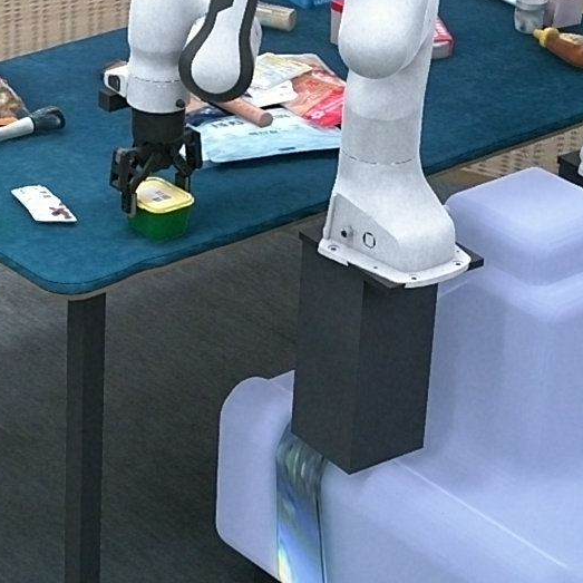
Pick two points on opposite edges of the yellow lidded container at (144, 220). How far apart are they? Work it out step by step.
True span: about 8.6 cm
Edge pixels: (128, 224), (187, 222)
Span in pixels = sqrt((187 - 128)^2 + (224 - 222)^2) = 59 px
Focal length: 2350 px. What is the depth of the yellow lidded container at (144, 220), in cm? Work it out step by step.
Depth = focal length * true span / span in pixels = 2350 * 8.6 / 59 = 342.5 cm
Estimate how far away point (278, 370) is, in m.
4.50
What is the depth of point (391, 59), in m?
3.07
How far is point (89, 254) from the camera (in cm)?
324.5
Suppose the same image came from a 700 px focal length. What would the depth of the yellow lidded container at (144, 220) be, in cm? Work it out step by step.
Depth = focal length * true span / span in pixels = 700 * 8.6 / 59 = 102.0 cm
